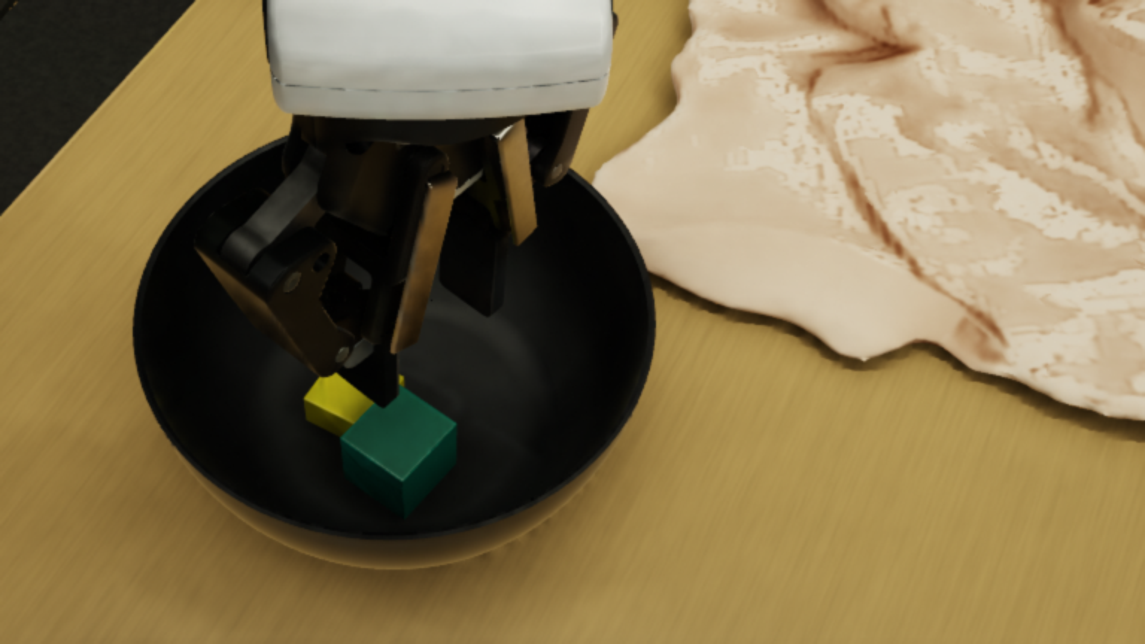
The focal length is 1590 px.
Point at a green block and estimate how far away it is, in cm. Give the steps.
Location: (395, 477)
Edge pixels: (361, 490), (436, 408)
Apparent size = sqrt((436 - 361)^2 + (490 - 408)^2) = 111 px
Real size: about 4.0 cm
Depth = focal length * real size / apparent size = 1590 * 4.0 / 111 = 57.3 cm
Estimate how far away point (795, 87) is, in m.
0.658
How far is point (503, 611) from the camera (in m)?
0.535
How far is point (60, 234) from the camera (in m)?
0.614
